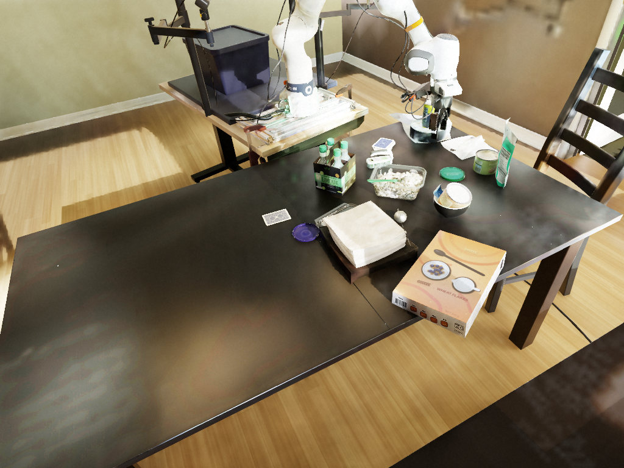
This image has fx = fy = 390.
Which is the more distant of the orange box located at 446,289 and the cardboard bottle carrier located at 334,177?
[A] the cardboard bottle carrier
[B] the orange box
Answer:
A
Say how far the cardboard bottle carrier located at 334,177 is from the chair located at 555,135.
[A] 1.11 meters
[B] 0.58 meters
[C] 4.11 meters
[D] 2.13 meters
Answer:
A
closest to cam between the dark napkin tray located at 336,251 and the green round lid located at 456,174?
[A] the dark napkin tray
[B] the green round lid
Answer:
A
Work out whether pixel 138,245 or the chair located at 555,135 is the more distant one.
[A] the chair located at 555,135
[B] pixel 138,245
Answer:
A
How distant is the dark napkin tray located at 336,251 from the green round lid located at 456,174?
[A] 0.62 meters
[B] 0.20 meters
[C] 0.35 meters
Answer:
A
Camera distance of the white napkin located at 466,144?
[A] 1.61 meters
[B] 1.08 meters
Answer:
A
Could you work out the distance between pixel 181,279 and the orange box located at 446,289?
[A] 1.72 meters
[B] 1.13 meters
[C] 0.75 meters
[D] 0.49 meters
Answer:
C
